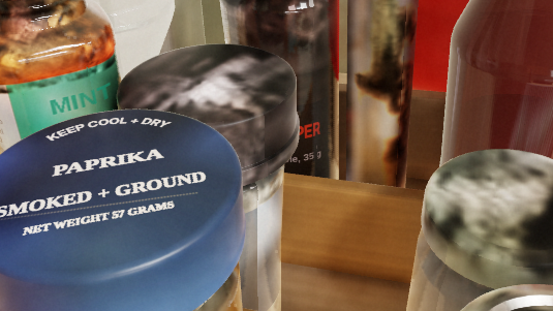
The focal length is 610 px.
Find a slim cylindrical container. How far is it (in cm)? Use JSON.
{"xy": [376, 44], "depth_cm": 19.8}
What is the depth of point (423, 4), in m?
0.300
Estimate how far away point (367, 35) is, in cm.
19.8
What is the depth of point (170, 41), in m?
0.306
